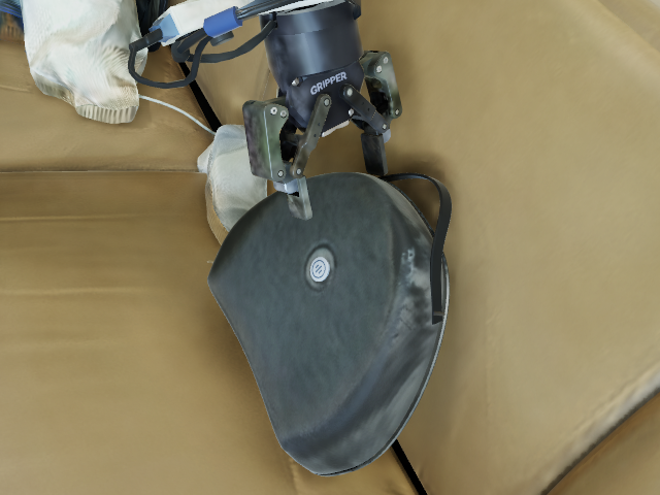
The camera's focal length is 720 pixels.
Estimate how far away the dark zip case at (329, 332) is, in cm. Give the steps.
Real size ≈ 26.3 cm
Edges: (329, 173), (329, 476)
Size in pixels = 476 - 173 = 303 px
Distance = focal length · real size / size in pixels = 720 · 26.3 / 303 = 62.5 cm
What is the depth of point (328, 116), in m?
0.568
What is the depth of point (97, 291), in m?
0.711
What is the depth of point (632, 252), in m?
0.508
